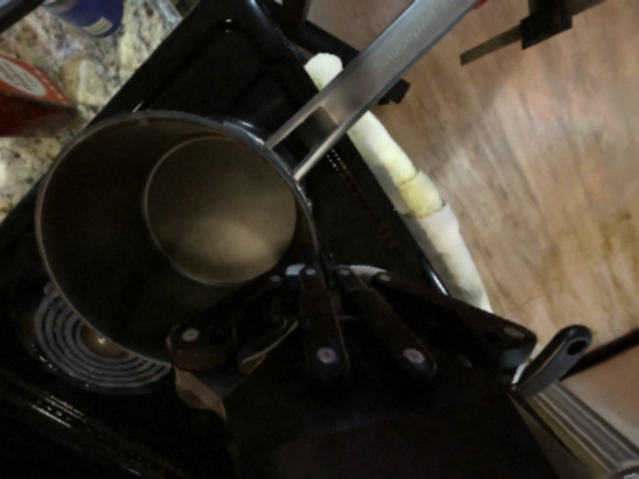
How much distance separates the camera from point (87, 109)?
24.6 cm

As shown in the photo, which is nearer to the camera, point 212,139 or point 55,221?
point 55,221

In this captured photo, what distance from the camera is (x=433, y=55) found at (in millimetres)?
1103

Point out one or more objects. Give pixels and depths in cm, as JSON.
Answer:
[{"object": "spice bottle", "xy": [3, 100], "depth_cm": 16.4}, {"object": "dark saucepan", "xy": [211, 208], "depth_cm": 23.9}]

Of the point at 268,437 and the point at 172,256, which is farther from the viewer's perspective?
the point at 172,256

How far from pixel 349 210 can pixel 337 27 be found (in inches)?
41.09

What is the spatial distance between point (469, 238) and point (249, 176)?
58.35 inches

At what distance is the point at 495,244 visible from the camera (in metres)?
1.51

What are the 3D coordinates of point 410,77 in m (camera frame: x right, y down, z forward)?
(0.351, -0.667, 1.115)

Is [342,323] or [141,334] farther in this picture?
[141,334]

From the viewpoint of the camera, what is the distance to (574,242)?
1.60 metres

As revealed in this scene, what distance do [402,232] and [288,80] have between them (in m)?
0.20

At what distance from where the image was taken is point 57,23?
21.5cm

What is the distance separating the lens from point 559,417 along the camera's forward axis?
143.3 cm

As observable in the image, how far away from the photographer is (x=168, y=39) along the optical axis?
0.653 ft

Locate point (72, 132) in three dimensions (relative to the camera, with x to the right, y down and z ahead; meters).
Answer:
(-0.293, -0.127, 0.249)

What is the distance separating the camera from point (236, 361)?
0.261ft

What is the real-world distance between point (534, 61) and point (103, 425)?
1.79 metres
